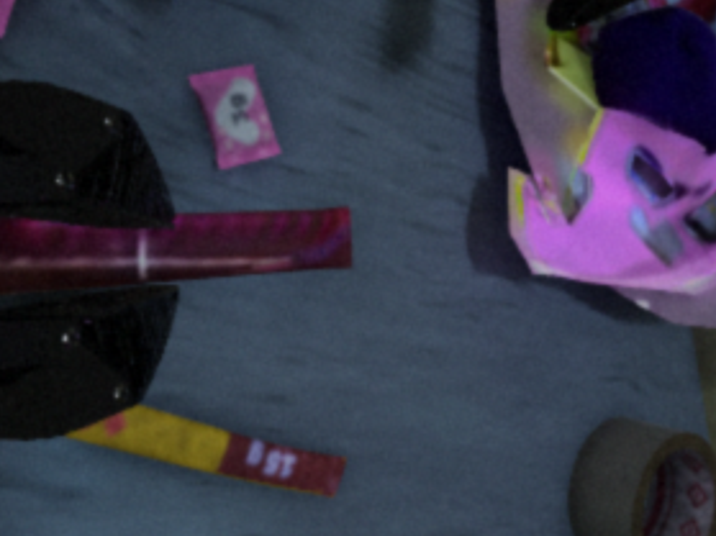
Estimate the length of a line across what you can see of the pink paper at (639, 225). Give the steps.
True size ≈ 8.9 cm
Edges: (630, 286), (656, 126)
Size in the image = √((656 − 630)² + (286 − 126)²) = 162 px
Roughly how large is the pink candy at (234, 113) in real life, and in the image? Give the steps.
True size ≈ 4.0 cm
Edges: (220, 69), (249, 161)
Size in the image = √((249 − 220)² + (161 − 69)²) = 96 px
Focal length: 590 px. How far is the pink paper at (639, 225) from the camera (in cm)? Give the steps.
Distance from the camera = focal length × true size / size in the image = 590 × 8.9 / 162 = 32.4 cm
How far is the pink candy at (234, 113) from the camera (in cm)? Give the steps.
Distance from the camera = focal length × true size / size in the image = 590 × 4.0 / 96 = 24.6 cm
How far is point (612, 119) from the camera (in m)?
0.330
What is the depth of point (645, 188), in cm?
35.0
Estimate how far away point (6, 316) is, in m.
0.128
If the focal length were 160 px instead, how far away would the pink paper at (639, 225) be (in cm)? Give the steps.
Distance from the camera = focal length × true size / size in the image = 160 × 8.9 / 162 = 8.8 cm
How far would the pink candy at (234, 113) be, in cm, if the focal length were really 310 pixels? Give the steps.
Distance from the camera = focal length × true size / size in the image = 310 × 4.0 / 96 = 12.9 cm
